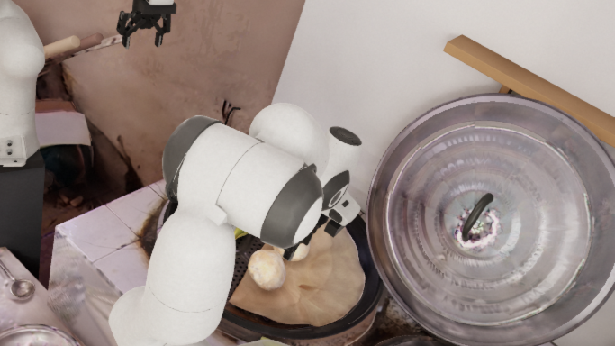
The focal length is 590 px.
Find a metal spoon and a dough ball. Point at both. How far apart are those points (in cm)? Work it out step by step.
Metal spoon: at (22, 287), depth ≈ 169.2 cm
Dough ball: at (267, 276), depth ≈ 149.9 cm
Gap in the image plane ≈ 70.1 cm
Depth gap = 169.2 − 149.9 = 19.3 cm
Distance = √(gap in the image plane² + depth gap²) = √(70.1² + 19.3²) = 72.7 cm
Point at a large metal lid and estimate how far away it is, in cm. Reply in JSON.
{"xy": [458, 205], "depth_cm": 140.4}
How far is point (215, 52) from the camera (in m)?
2.11
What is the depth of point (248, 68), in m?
2.04
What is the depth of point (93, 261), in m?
1.45
